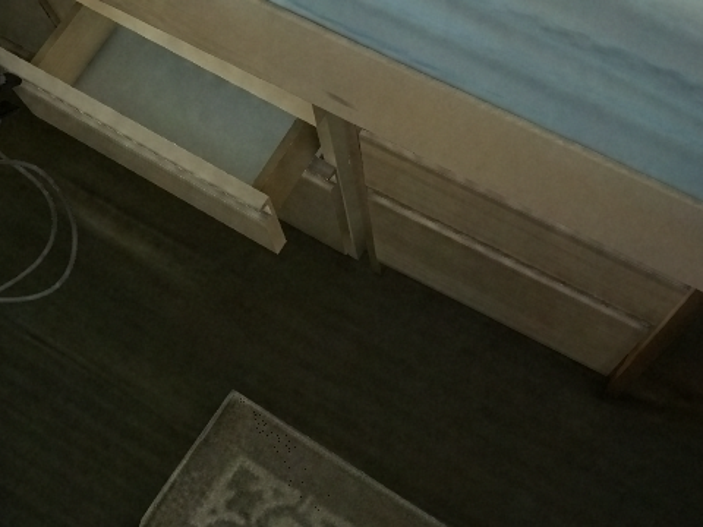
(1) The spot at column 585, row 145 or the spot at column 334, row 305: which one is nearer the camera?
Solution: spot at column 585, row 145
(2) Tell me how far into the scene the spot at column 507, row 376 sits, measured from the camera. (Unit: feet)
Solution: 4.7
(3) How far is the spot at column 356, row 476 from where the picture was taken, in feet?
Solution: 4.6
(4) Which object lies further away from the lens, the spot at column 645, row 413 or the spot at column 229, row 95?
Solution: spot at column 645, row 413
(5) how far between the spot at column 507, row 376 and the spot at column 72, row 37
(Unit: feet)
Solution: 2.6
